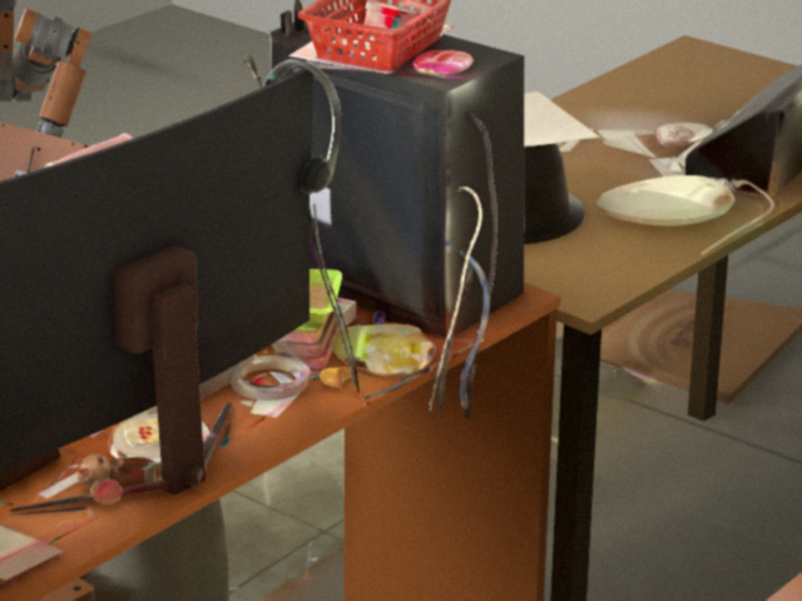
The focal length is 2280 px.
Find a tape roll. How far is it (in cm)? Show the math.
Position in the image: (249, 387)
Endpoints: (232, 378), (309, 378)
Span in pixels = 309 − 232 = 77 px
True span ≈ 10.0 cm
Distance from the camera = focal length × true span / span in pixels = 2280 × 10.0 / 77 = 296.1 cm
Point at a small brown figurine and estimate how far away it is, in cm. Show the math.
Position in the image: (99, 466)
Endpoints: (83, 459), (117, 499)
Span in pixels = √((117 − 83)² + (499 − 459)²) = 52 px
True span ≈ 6.5 cm
Distance from the camera = focal length × true span / span in pixels = 2280 × 6.5 / 52 = 285.0 cm
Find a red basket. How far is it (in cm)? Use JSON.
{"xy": [387, 54], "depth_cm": 297.5}
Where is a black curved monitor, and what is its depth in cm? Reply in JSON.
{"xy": [208, 291], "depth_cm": 275.6}
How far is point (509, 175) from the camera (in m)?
3.10
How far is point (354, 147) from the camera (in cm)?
305.5
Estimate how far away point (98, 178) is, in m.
2.54
